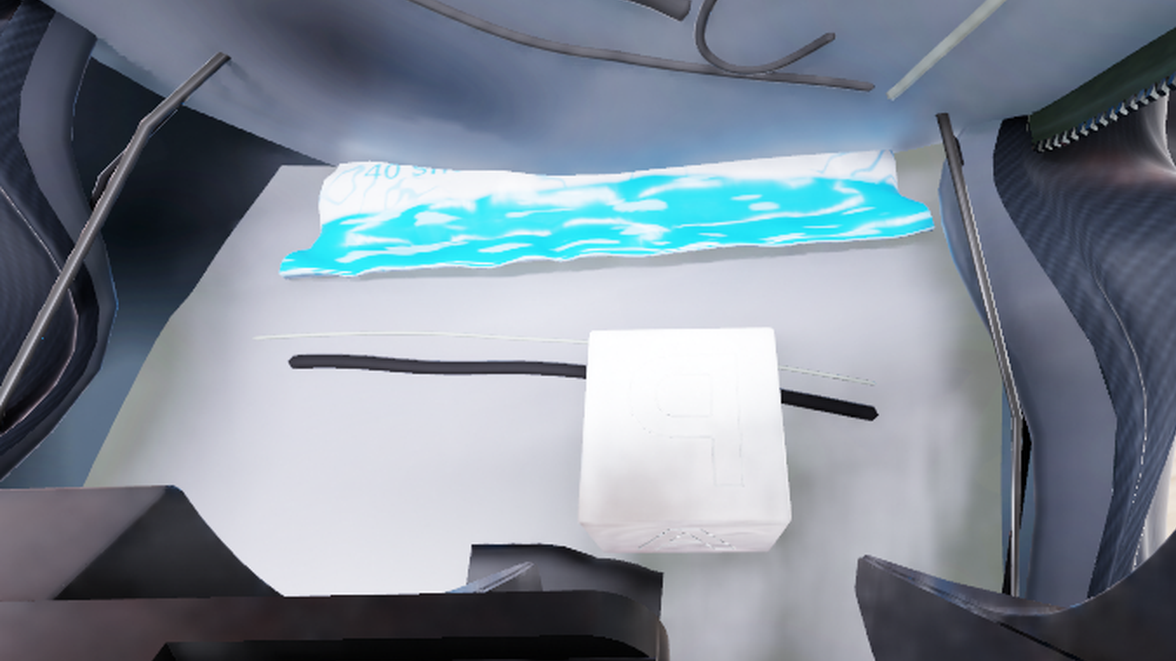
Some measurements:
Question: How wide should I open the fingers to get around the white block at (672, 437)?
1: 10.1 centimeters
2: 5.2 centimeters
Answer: 2

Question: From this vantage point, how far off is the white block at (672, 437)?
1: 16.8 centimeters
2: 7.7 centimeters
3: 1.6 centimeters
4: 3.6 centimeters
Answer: 1

